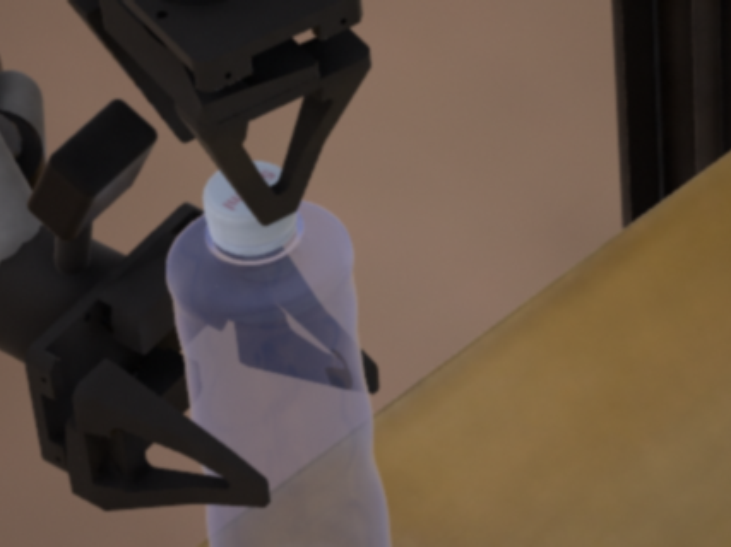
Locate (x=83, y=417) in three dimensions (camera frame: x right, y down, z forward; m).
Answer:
(-0.106, 0.054, 1.315)

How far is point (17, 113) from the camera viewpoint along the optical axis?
1.45 meters

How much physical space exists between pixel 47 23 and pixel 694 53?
1234 mm

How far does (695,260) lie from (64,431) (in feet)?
1.09

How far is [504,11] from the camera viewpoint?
9.441 ft

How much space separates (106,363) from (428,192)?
141.9 centimetres

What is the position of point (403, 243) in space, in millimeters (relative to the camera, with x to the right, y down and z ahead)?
(29, -23, 2685)

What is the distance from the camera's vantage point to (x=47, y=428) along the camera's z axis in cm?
135.1

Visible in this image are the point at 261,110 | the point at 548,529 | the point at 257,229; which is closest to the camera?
the point at 261,110

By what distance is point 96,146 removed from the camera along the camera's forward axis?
4.250 ft

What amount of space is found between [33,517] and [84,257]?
1177 millimetres

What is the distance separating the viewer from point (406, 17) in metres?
2.88

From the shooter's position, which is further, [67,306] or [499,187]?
[499,187]

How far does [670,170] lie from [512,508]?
0.43 meters

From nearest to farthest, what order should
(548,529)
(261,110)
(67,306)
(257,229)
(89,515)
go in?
(261,110) < (257,229) < (67,306) < (548,529) < (89,515)

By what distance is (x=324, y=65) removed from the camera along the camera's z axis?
3.876 feet

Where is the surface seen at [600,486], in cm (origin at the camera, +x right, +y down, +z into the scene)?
(9.8, 8.9, 145.8)

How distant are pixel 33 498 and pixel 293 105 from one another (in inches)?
17.88

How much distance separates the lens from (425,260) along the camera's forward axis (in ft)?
8.76

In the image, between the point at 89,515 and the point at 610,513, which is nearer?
the point at 610,513

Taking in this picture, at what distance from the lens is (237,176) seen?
119.9 cm

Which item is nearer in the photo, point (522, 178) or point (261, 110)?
point (261, 110)

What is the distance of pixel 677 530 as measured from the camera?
4.713 ft
